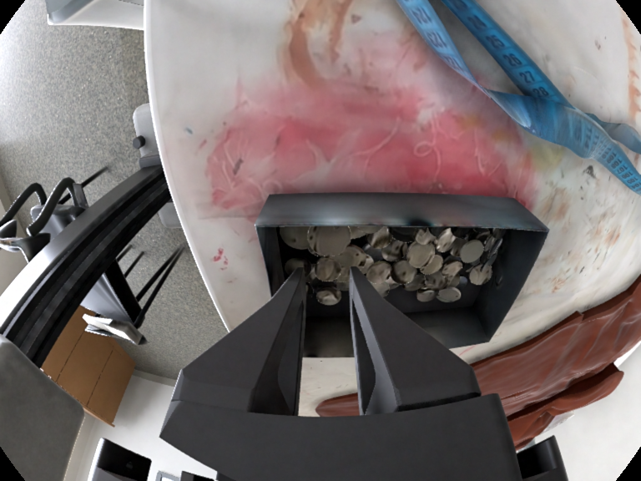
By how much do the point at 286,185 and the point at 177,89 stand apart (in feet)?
0.210

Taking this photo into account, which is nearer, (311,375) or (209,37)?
(209,37)

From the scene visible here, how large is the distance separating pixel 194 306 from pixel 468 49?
1.627 metres

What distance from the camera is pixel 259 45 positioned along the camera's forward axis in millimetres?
76

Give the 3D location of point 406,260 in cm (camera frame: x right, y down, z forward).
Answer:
(4.2, 1.0, 12.3)

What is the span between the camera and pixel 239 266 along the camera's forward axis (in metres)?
0.136

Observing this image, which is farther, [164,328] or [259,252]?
[164,328]

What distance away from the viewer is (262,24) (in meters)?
0.071

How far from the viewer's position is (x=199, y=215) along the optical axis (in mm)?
118

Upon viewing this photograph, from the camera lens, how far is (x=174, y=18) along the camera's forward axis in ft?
0.216

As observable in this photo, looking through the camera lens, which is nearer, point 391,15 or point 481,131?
point 391,15

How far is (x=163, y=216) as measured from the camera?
84.0cm

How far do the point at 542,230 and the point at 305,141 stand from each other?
10.6cm

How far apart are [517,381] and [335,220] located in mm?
328

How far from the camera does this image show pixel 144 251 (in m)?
1.182

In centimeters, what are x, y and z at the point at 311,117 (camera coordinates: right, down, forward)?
(-0.3, -4.7, 9.3)

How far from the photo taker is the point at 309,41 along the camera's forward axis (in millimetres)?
76
